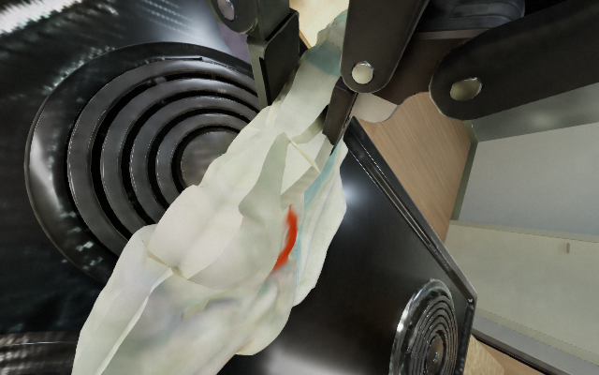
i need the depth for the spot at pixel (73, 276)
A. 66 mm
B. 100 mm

B

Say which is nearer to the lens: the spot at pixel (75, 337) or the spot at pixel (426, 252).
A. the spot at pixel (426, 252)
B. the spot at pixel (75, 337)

B

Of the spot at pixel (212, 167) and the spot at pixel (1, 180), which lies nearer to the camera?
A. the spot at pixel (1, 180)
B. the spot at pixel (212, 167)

B

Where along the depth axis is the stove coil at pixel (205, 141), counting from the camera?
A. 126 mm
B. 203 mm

A

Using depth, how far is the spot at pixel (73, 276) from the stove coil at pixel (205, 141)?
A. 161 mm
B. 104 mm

B

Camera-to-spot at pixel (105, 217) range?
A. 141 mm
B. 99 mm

B

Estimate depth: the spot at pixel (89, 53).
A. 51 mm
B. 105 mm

B

